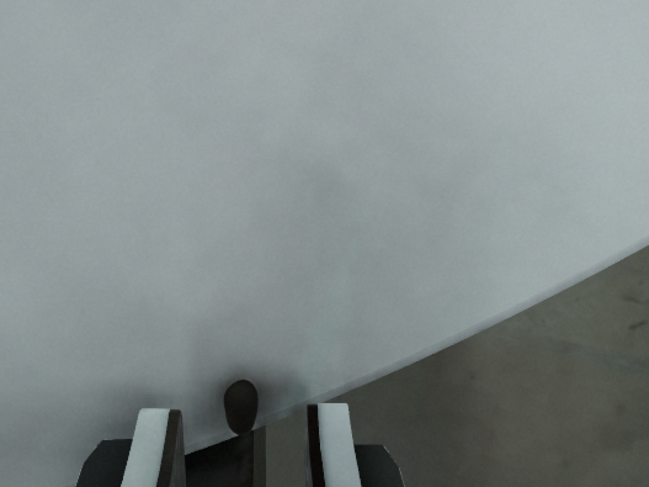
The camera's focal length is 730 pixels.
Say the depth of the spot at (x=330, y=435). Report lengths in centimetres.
10.8
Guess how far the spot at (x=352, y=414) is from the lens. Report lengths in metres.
1.030
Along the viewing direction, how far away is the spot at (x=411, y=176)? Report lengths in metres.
0.113
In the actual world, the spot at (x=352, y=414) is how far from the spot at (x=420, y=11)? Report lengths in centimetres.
96.6
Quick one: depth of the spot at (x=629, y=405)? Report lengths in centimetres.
105.0
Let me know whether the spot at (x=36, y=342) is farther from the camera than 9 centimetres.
yep
